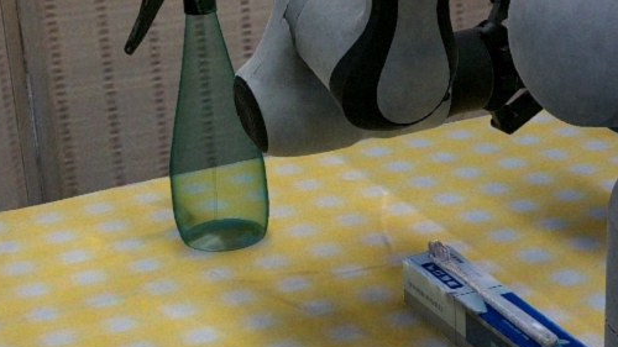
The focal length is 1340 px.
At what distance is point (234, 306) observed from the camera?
3.922ft

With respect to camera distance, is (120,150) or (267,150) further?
(120,150)

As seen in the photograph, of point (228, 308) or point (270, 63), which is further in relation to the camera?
point (228, 308)

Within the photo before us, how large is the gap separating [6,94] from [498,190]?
0.66 m

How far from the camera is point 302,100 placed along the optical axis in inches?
43.24

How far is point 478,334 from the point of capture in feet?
3.48

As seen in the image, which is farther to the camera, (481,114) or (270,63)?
(481,114)

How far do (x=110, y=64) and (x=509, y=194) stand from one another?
2.041ft

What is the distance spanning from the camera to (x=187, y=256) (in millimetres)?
1306

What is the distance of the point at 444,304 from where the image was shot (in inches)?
43.65

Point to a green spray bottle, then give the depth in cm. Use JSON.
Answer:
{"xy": [230, 184], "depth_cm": 128.2}

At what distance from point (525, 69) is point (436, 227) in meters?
0.66

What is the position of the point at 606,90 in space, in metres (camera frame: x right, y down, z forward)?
(0.145, -0.040, 0.659)

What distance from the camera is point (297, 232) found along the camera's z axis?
1.34m

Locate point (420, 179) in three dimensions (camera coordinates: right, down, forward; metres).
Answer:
(0.122, 0.007, 1.465)

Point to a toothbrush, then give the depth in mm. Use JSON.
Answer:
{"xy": [534, 327], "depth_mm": 1017}

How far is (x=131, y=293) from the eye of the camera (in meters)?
1.23

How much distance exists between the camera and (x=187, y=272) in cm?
127.1

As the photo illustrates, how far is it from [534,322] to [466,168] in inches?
18.85
